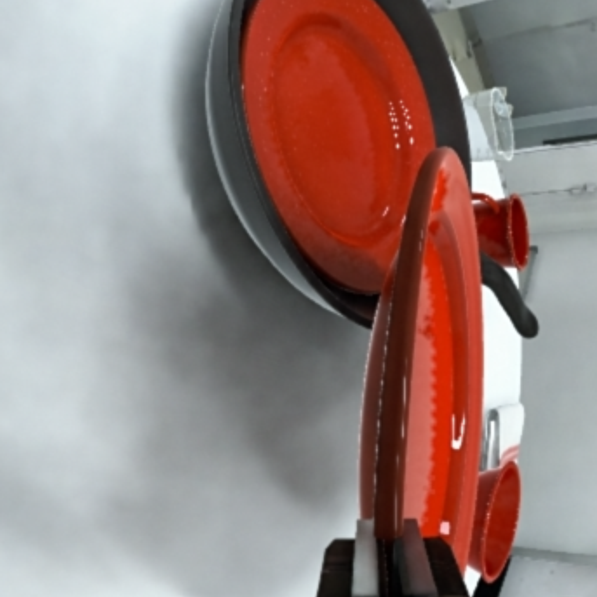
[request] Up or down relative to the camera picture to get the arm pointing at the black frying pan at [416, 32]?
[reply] up
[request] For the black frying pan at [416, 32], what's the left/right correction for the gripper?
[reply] right by 1.8 inches
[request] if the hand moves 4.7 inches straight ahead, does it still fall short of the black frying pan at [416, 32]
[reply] yes
